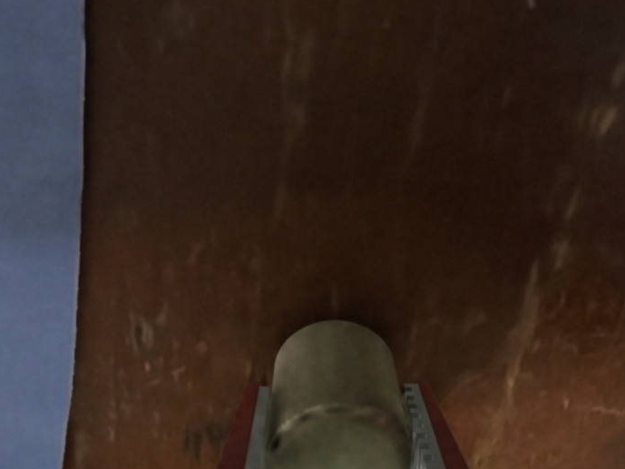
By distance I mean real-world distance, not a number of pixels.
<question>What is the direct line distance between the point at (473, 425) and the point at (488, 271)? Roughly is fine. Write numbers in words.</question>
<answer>Six centimetres.</answer>
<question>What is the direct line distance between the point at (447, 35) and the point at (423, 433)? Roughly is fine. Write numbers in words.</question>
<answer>Ten centimetres.</answer>
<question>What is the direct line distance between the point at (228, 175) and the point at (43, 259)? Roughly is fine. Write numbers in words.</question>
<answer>Six centimetres.</answer>
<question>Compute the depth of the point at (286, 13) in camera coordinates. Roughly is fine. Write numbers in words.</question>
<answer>Fifteen centimetres.</answer>
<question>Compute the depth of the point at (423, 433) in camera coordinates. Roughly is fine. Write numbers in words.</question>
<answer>Fourteen centimetres.</answer>
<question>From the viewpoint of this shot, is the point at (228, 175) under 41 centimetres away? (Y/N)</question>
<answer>Y.</answer>
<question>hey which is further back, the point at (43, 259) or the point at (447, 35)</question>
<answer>The point at (43, 259).</answer>
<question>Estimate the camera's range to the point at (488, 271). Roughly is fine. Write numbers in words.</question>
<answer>Eighteen centimetres.</answer>
